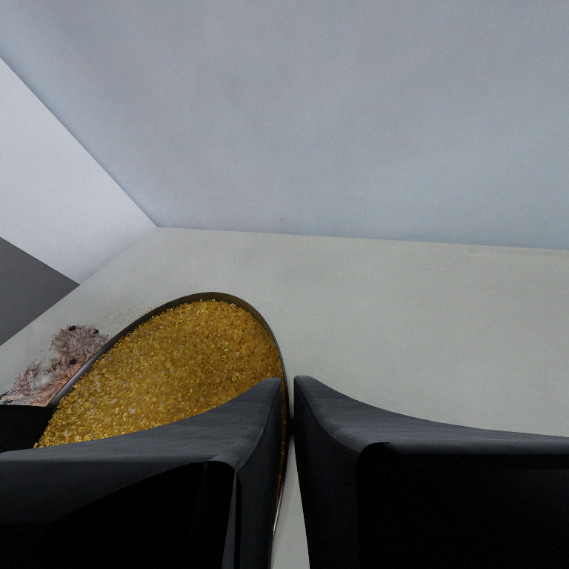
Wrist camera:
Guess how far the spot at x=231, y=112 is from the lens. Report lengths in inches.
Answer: 10.6 in
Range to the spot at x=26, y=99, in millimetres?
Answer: 466 mm
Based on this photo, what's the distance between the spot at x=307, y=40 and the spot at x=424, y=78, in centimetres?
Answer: 11.5 cm
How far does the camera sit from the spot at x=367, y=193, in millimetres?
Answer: 262 mm
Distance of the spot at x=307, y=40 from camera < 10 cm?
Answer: no
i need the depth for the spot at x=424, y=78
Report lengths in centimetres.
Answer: 16.6 cm
